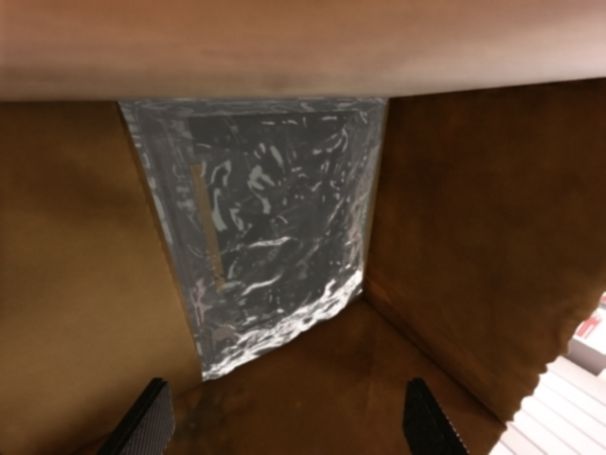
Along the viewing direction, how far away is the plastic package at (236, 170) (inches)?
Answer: approximately 5.0 in
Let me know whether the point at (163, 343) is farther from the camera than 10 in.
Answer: no
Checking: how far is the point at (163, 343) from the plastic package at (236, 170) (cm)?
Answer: approximately 13.8 cm
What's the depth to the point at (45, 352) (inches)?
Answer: approximately 5.3 in
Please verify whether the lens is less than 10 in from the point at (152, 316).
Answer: yes
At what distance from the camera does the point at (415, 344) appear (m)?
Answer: approximately 0.241 m
